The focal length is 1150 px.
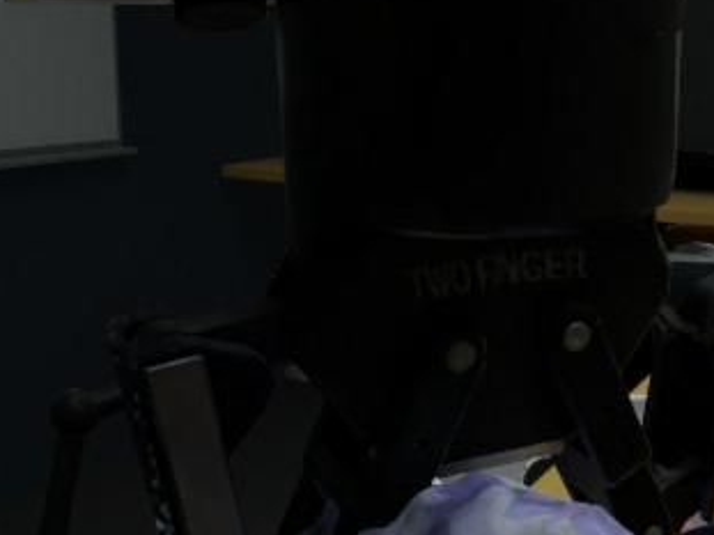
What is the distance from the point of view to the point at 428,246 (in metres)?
0.211

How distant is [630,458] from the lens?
23.3 cm

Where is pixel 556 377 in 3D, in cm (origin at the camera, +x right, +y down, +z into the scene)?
(4.0, 2.2, 22.6)

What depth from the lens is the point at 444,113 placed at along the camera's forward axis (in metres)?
0.186

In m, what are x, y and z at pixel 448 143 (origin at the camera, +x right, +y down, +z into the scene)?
(0.015, -0.020, 0.187)

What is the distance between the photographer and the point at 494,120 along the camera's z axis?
0.606 feet

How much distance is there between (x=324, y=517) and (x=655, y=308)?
0.263 ft

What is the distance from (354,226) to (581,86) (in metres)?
0.061

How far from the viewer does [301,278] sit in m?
0.209

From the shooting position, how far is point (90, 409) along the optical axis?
2.840 feet

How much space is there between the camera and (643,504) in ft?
0.794

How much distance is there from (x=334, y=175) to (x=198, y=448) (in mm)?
52

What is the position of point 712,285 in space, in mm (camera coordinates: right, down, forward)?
(76, 4, 239)

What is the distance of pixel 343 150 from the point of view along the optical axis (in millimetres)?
196

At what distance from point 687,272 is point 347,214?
0.281 feet

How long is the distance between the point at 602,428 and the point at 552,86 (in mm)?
78

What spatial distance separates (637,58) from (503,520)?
0.084 metres

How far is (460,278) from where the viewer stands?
0.706 ft
